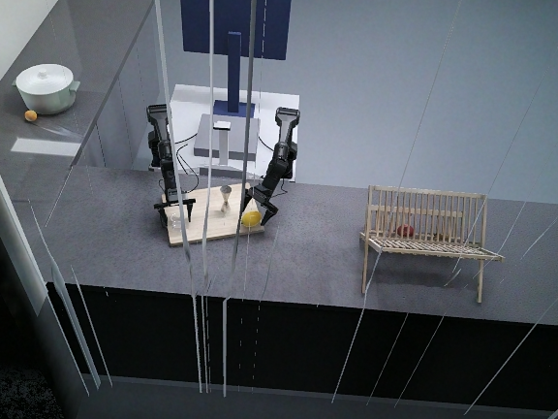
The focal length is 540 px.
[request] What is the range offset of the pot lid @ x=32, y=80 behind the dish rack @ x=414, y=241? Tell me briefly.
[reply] In this image, the pot lid @ x=32, y=80 is behind the dish rack @ x=414, y=241 by roughly 0.51m.
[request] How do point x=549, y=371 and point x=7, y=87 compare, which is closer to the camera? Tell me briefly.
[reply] Comparing point x=549, y=371 and point x=7, y=87, the smaller distance from the camera belongs to point x=549, y=371.
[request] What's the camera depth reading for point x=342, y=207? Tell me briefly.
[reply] The distance from the camera to point x=342, y=207 is 2.29m.
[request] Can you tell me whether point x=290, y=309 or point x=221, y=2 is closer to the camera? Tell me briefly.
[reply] Between point x=221, y=2 and point x=290, y=309, the nearer to the camera turns out to be point x=290, y=309.
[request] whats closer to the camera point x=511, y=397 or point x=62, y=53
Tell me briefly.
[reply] Comparing point x=511, y=397 with point x=62, y=53, the nearer to the camera is point x=511, y=397.
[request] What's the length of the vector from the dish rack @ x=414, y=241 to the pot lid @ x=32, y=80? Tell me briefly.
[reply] Between the dish rack @ x=414, y=241 and the pot lid @ x=32, y=80, the distance is 1.88m.
